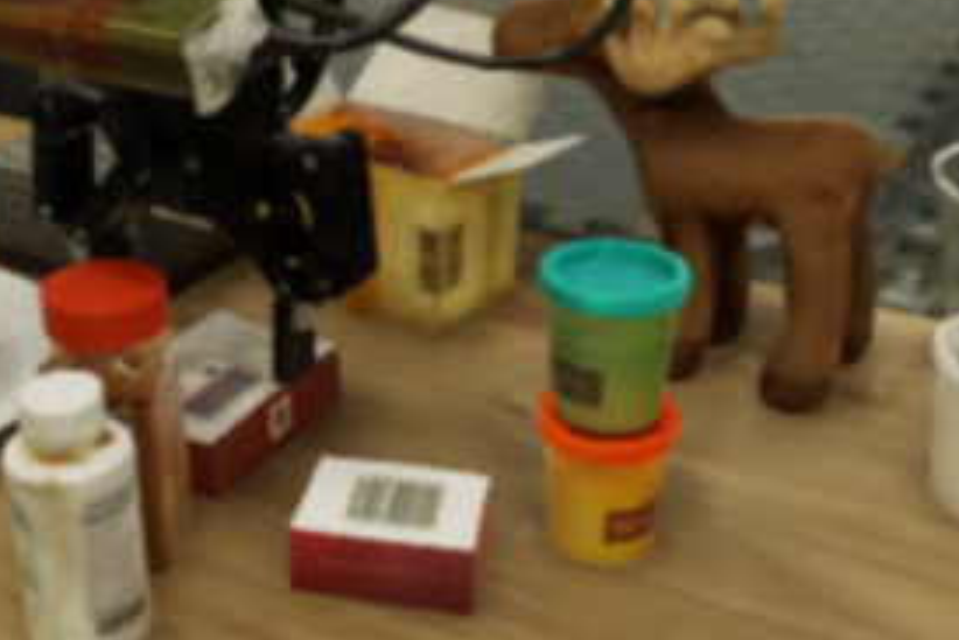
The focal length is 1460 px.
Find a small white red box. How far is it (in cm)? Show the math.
Location: (432, 512)
Edge pixels: (294, 519), (485, 547)
Size in pixels = √((485 - 294)² + (547 - 519)²) = 193 px
Real size ≈ 6.8 cm
Distance = focal length · real size / size in pixels = 1460 · 6.8 / 193 = 51.4 cm
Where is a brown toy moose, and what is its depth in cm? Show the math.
Location: (831, 197)
Edge pixels: (661, 5), (842, 366)
Size in pixels = √((842 - 661)² + (366 - 5)²) = 404 px
Real size ≈ 17.0 cm
Distance = focal length · real size / size in pixels = 1460 · 17.0 / 404 = 61.4 cm
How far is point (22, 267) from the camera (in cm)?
75.9
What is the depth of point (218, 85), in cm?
42.6
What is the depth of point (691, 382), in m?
0.652
